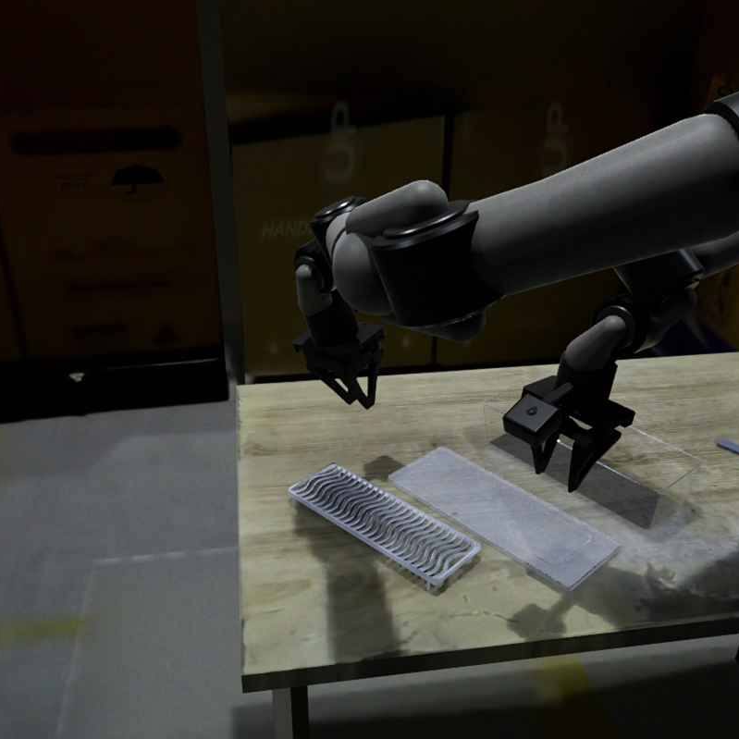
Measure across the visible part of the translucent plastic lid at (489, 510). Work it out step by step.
True size ≈ 28.3 cm
Edges: (406, 465), (597, 568)
Apparent size = √((597 − 406)² + (568 − 465)²) = 217 px
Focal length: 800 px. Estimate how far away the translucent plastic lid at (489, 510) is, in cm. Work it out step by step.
Depth = focal length × true size ÷ apparent size = 800 × 28.3 ÷ 217 = 104.3 cm
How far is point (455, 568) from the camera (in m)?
0.885
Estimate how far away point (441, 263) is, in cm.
51.6
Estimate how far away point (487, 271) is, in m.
0.519
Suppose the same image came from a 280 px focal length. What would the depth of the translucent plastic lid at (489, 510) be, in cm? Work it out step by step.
Depth = focal length × true size ÷ apparent size = 280 × 28.3 ÷ 217 = 36.5 cm
